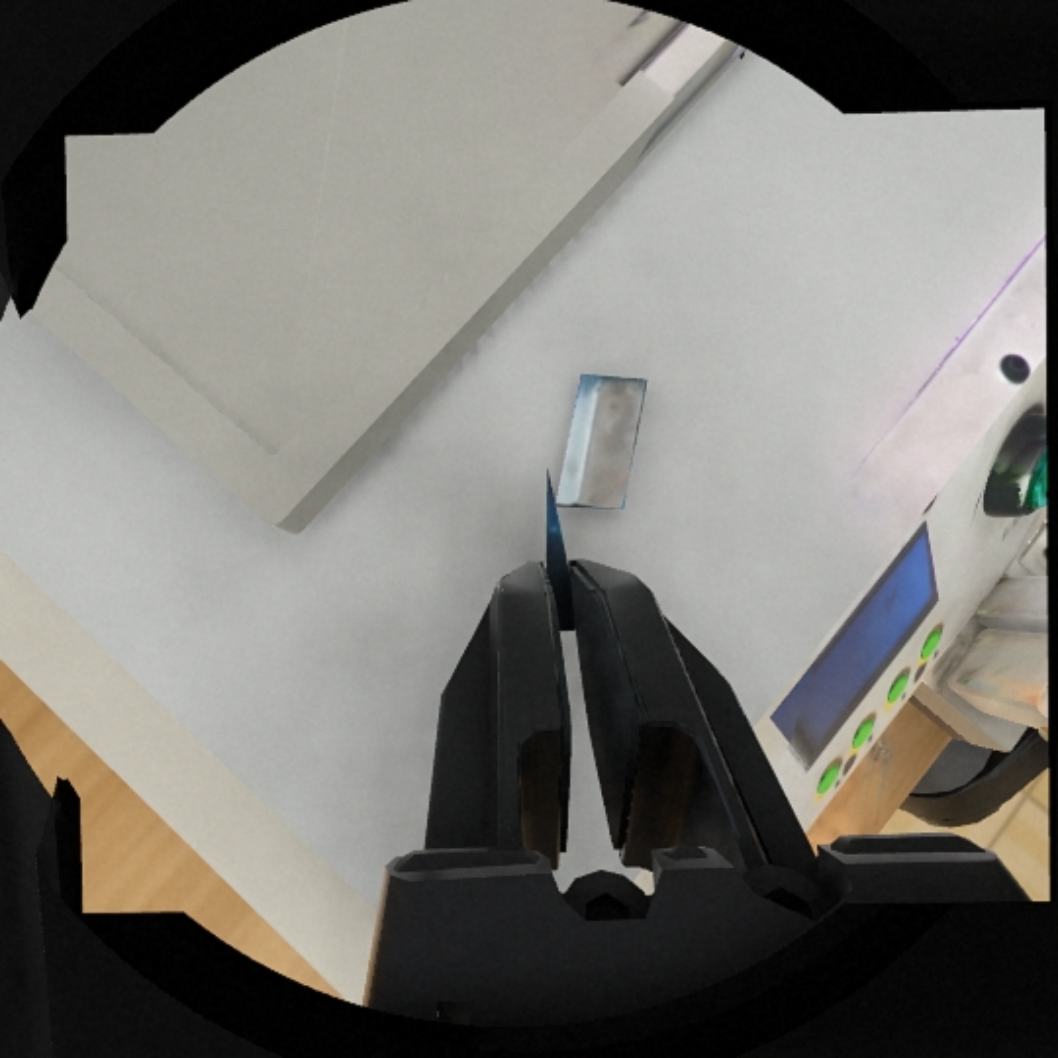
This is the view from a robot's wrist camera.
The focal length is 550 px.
> Which of the two, the thin dark blade seen at x=563, y=596 or the silver metal blade seen at x=598, y=453, is further from the camera?
[a] the silver metal blade [b] the thin dark blade
a
> Edge to edge, how wide is the silver metal blade seen at x=598, y=453?
[a] 3.2 cm [b] 1.8 cm
b
> What would the silver metal blade seen at x=598, y=453 measure tip to tip?
[a] 3.7 cm [b] 1.8 cm
a
